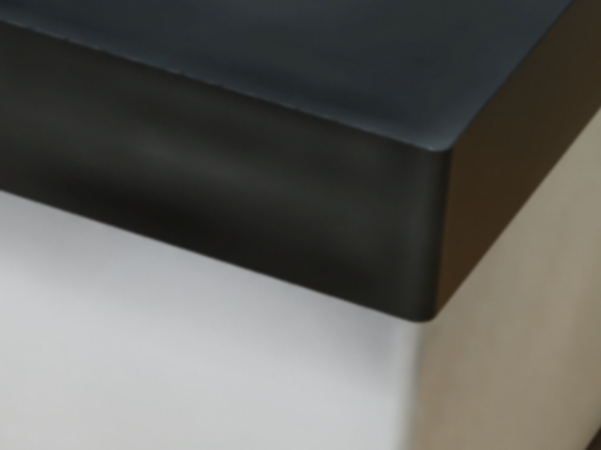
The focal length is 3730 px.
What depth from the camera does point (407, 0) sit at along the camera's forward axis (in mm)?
397

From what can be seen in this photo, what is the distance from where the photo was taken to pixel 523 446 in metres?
0.440

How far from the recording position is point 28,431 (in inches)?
16.49

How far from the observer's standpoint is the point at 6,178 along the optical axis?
399mm

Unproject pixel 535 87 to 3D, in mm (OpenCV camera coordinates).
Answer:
(25, -15, 395)

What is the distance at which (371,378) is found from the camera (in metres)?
0.393

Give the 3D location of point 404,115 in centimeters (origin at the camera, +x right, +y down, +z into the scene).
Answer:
(1.1, -1.1, 37.8)

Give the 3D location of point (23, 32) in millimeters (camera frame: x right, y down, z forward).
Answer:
(-29, -20, 388)

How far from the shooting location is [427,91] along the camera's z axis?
1.252 feet

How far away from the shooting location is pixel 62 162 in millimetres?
395

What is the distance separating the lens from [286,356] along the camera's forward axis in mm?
397

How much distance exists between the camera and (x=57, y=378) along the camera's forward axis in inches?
16.25
